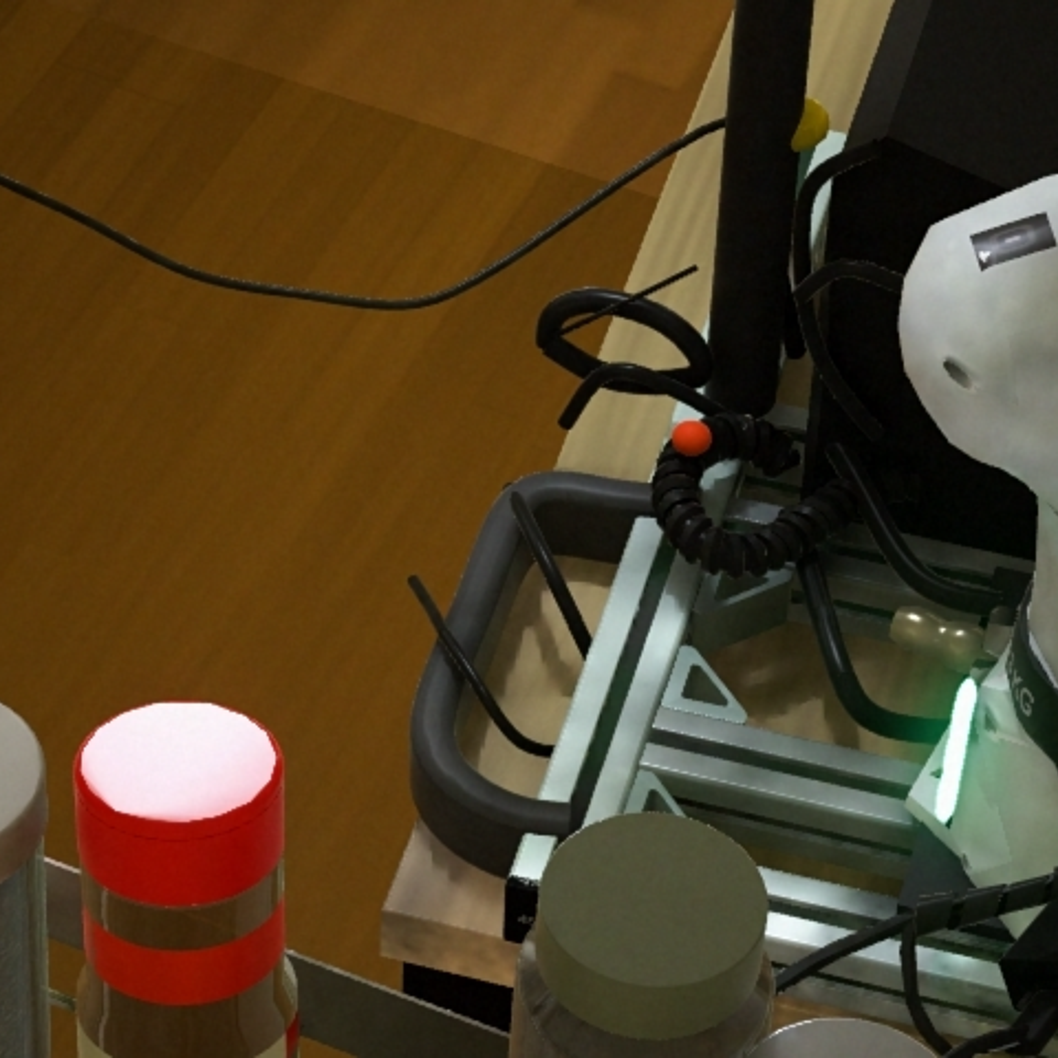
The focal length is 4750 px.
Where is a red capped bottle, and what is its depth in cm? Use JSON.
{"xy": [139, 829], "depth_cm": 87.1}
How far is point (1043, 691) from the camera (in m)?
1.903
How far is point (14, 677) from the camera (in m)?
3.287
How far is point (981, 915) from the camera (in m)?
1.461
